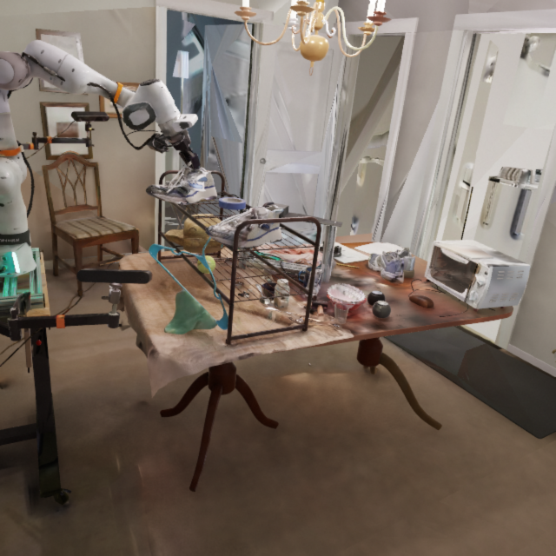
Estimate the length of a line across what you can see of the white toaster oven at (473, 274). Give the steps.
Physical span ~ 41.4 cm
Edge pixels: (429, 255), (521, 296)
Apparent span = sqrt((521 - 429)**2 + (296 - 255)**2) = 101 px
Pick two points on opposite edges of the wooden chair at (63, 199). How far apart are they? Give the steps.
Physical span ~ 81.0 cm
Edge pixels: (42, 165), (103, 264)
Apparent span = sqrt((103 - 42)**2 + (264 - 165)**2) = 116 px
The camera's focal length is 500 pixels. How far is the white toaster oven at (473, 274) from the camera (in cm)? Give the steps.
Depth = focal length * physical span / apparent span = 500 * 41.4 / 101 = 205.0 cm
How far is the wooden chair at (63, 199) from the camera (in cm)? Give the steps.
Depth = focal length * physical span / apparent span = 500 * 81.0 / 116 = 349.1 cm
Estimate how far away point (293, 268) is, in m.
2.205
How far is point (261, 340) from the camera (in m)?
1.620
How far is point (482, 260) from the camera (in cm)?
199.9
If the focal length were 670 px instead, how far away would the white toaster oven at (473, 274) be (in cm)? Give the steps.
Depth = focal length * physical span / apparent span = 670 * 41.4 / 101 = 274.6 cm
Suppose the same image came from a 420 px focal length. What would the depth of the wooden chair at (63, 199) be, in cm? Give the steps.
Depth = focal length * physical span / apparent span = 420 * 81.0 / 116 = 293.3 cm
